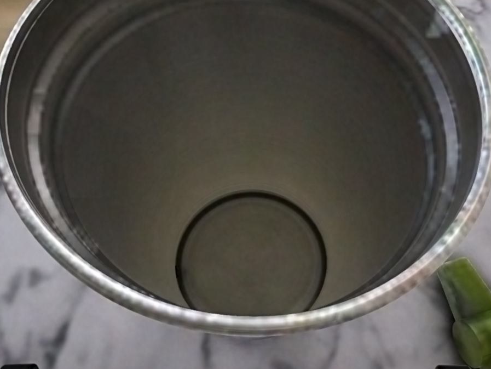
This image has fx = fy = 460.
Question: What is the remaining forward travel for the fingers to reach the silver cup? No need to be exact. Tell me briefly.
Answer: The approach depth from the fingertips to the silver cup is about 3 inches.

Question: Looking at the image, is the silver cup situated on the gripper's left or right? Tell me briefly.
Answer: To grasp the silver cup, the jaws have to slide right.

Question: my fingertips and the spot at (x=235, y=99): how far apart? No need to be exact. Tell me briefly.
Answer: Measured at the fingertips, my distance to the spot at (x=235, y=99) is 3 inches.

Question: Advance the TCP 1.4 inches along its approach direction: would it remain short of the spot at (x=217, y=148)?
Answer: Yes

